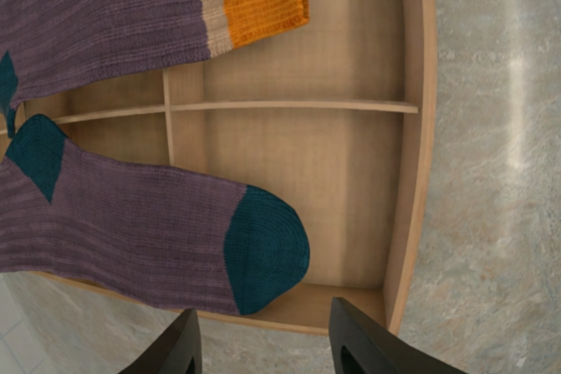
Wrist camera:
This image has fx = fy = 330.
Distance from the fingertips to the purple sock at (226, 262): 68 mm.
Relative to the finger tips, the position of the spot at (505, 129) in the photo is higher.
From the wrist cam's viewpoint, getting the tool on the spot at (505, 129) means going up.
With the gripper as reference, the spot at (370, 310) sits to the right.
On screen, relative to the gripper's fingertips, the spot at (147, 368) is lower.
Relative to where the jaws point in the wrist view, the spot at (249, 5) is 100 mm up.
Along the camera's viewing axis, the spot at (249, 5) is 118 mm out.
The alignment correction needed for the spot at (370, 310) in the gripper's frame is 62 mm right and 50 mm down.
